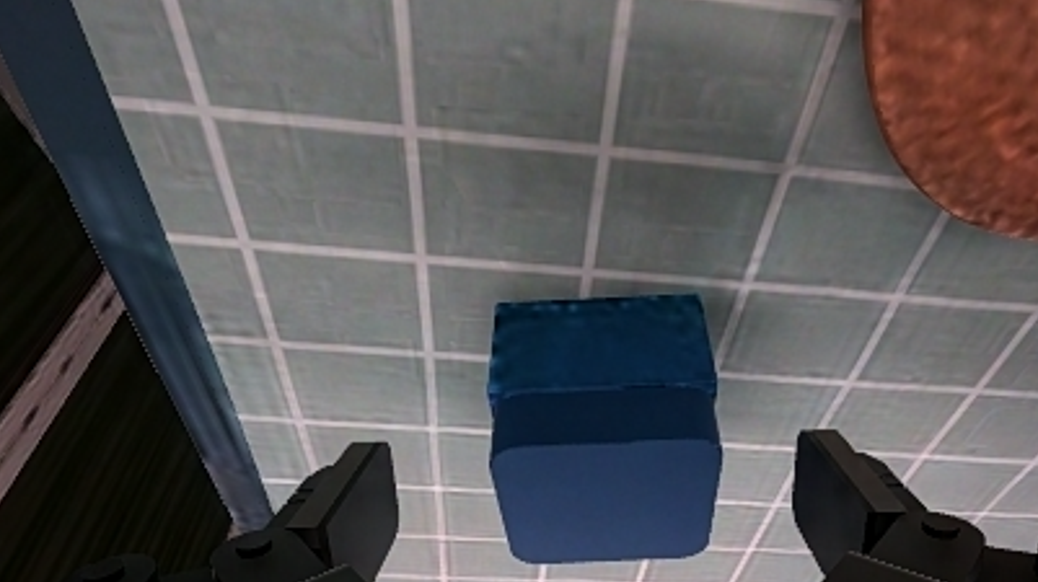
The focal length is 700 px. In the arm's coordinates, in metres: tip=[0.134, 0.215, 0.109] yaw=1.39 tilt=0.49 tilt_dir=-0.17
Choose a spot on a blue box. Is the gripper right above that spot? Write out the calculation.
Blue box: at (565, 373)
Spot straight below the gripper: (586, 262)
Gap right in the image ≈ -0.007 m
Gap up in the image ≈ -0.013 m
Image right, in the arm's axes = (cos(yaw), sin(yaw)) = (cos(1.39), sin(1.39)) = (0.180, 0.984)
Image up, in the arm's axes = (-sin(yaw), cos(yaw)) = (-0.984, 0.180)
Move = gap right × image right + gap up × image up = -0.007 × (0.180, 0.984) + (-0.013) × (-0.984, 0.180) = (0.012, -0.009) m
Target = tip + move = (0.134, 0.215) + (0.012, -0.009) = (0.146, 0.206) m
Length of the move = √(0.012² + (-0.009)²) = 0.015 m
Lined up (within 0.02 m)? 0.015 < 0.02, so yes
